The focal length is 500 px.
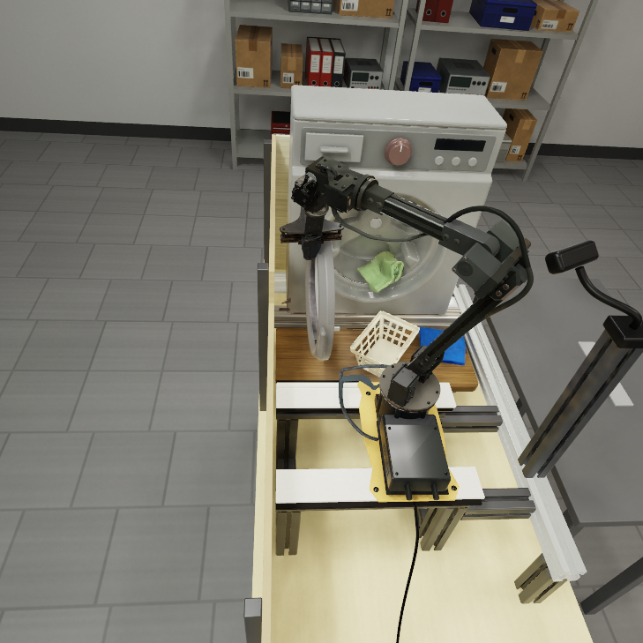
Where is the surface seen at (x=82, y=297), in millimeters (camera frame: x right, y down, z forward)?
(-1166, -116, 2420)

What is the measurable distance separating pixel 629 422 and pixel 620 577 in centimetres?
53.6

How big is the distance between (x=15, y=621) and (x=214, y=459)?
734 mm

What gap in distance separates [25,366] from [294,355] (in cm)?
156.3

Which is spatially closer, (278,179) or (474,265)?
(474,265)

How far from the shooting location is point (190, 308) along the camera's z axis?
2425 mm

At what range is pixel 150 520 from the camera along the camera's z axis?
5.465 ft

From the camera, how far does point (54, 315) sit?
7.613ft

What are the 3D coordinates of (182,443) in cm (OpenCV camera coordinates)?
(-53.1, 46.4, 188.7)

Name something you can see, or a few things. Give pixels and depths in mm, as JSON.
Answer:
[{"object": "washing machine dial", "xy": [401, 151], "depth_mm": 872}, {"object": "green cloth", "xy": [379, 270], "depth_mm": 1139}, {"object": "white plastic basket", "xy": [389, 355], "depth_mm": 1107}, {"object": "washing machine soap drawer", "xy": [348, 151], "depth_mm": 880}, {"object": "washing machine door", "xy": [324, 297], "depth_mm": 797}]

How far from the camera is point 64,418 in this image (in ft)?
6.317

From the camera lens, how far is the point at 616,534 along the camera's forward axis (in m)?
1.757

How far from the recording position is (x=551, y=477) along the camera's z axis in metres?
1.903

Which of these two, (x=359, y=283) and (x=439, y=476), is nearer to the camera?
(x=439, y=476)

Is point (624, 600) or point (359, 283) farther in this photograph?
point (624, 600)

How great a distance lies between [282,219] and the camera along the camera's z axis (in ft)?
4.563

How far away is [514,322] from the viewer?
1.420 metres

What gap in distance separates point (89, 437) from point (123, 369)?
0.346 meters
